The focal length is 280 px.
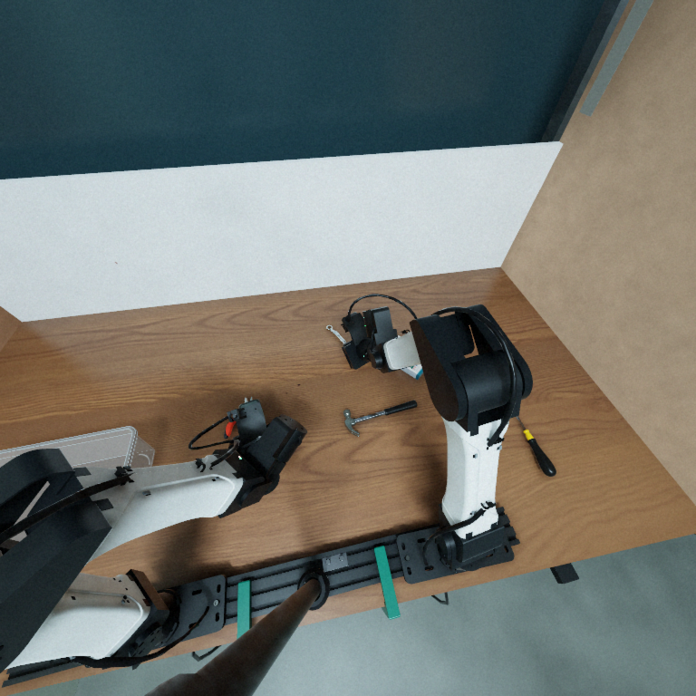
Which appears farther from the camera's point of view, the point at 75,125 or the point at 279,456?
the point at 75,125

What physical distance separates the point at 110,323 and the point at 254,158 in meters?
0.668

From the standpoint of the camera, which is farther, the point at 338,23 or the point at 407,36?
the point at 407,36

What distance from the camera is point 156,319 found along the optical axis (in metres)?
0.881

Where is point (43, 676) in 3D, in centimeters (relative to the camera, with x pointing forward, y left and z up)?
(42.7, 46.4, -50.2)

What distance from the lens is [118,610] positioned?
0.302 meters

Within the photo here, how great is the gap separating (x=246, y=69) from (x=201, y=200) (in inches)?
12.38

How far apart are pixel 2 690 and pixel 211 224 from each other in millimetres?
914

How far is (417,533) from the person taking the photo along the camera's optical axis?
0.512m

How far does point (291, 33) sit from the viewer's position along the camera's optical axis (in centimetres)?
62.3

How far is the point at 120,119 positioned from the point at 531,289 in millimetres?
1220

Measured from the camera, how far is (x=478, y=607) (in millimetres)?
1016

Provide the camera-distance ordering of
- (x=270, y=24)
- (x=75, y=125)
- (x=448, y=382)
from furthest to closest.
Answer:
(x=75, y=125) → (x=270, y=24) → (x=448, y=382)

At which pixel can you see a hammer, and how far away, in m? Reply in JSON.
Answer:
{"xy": [349, 427], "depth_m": 0.646}

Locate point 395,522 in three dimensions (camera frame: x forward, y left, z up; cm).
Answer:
(54.7, -9.3, -34.2)

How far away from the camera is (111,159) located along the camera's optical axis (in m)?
0.725

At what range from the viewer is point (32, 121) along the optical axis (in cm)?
64.2

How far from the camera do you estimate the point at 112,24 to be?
0.562 metres
